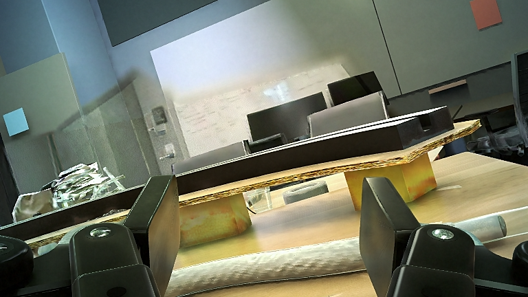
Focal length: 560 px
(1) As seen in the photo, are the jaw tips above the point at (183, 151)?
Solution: No.
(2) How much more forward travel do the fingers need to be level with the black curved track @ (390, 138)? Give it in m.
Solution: Close to 0.255 m.
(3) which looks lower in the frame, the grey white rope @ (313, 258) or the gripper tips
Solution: In the frame, the grey white rope @ (313, 258) appears lower than the gripper tips.
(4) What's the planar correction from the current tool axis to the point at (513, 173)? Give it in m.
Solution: The in-plane displacement from the gripper axis to the point at (513, 173) amounts to 0.191 m right and 0.078 m down.
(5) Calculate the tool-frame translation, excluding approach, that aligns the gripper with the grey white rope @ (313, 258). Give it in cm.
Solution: The gripper should go 2.6 cm right and 8.5 cm down.
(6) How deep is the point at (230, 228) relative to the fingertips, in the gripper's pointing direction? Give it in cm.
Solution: About 35.7 cm.
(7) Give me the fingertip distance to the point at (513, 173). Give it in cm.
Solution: Around 33.2 cm to the point at (513, 173).
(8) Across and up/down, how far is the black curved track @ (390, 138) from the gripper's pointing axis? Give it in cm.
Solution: The in-plane displacement from the gripper axis to the black curved track @ (390, 138) amounts to 9.3 cm right and 4.8 cm down.
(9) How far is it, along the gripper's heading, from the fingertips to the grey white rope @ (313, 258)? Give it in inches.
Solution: Around 5.3 in forward.
